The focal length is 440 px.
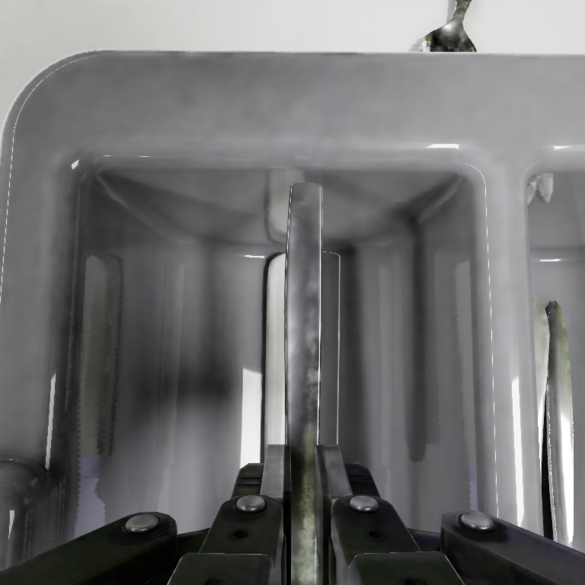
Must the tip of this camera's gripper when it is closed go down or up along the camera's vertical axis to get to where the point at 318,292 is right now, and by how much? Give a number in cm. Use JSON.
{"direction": "up", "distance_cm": 5.4}

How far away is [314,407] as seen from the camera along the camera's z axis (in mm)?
121

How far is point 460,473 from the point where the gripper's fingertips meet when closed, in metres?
0.04

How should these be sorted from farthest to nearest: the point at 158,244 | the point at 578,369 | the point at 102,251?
1. the point at 578,369
2. the point at 158,244
3. the point at 102,251

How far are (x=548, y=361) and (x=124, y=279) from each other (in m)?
0.19

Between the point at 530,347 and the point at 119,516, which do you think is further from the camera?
the point at 119,516

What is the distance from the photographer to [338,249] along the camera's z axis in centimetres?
20.5

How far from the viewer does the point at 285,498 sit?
0.09 m

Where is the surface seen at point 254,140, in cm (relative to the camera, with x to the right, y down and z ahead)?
(-1.0, -4.1, 11.9)

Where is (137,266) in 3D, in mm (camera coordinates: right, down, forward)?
(-55, -9, 155)

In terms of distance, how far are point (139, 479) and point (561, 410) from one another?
182 mm

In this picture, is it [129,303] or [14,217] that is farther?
[129,303]

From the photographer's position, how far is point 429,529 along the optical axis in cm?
14.5

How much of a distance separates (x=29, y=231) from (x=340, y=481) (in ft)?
0.33

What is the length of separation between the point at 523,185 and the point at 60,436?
140mm

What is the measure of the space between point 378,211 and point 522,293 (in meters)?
0.06

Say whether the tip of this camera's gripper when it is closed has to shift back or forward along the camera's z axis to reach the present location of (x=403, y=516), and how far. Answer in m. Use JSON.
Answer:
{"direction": "forward", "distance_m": 0.044}

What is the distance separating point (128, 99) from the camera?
12.1cm

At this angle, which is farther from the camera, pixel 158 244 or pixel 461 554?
pixel 158 244

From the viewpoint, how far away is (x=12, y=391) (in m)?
0.11

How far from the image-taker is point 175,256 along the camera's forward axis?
185 mm

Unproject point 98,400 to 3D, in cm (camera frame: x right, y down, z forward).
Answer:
(-5.7, 3.2, 12.9)

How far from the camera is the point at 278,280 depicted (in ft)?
0.66

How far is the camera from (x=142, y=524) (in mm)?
72

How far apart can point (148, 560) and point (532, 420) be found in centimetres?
9.5

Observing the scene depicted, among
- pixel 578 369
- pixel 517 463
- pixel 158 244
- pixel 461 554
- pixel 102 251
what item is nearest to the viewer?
pixel 461 554

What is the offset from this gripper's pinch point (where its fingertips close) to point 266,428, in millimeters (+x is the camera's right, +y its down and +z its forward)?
(-14, 7, 72)
